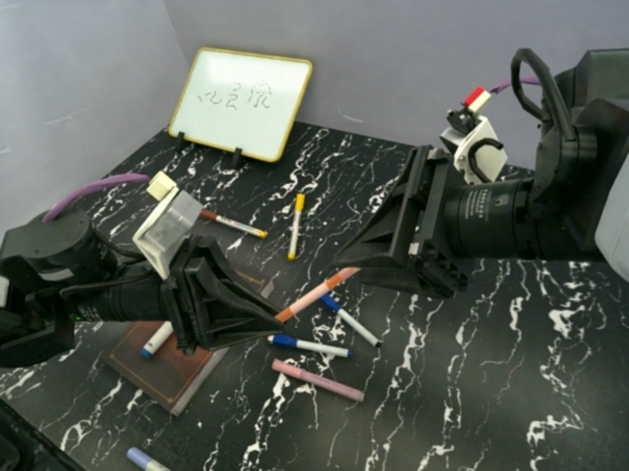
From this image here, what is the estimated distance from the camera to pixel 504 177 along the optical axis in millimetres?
655

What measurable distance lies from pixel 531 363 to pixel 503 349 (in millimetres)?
33

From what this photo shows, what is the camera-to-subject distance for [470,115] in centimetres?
31.2

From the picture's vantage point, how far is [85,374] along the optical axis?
1.632ft

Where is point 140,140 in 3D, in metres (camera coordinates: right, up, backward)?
(-0.414, 0.227, -0.873)

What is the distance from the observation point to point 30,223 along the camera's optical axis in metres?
0.308

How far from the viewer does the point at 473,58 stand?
0.595 metres

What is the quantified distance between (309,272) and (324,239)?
0.068 meters

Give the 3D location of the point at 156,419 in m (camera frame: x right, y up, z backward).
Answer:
(-0.195, -0.227, -0.451)

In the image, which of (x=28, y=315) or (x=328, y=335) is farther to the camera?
(x=328, y=335)

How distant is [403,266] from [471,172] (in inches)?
4.07

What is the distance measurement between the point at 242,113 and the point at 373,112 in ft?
0.883

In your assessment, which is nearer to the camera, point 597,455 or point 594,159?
point 594,159

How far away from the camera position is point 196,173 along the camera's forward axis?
75.2 centimetres

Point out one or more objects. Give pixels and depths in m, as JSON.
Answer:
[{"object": "orange pen", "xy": [323, 286], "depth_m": 0.357}, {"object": "white marker", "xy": [324, 347], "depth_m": 0.477}, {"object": "white pen", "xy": [294, 237], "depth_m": 0.602}, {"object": "pink cap", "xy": [296, 373], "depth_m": 0.457}, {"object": "whiteboard", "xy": [212, 100], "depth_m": 0.793}]

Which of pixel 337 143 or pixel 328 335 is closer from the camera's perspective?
pixel 328 335

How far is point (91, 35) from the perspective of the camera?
71.5 centimetres

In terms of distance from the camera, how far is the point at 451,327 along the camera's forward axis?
0.487 metres
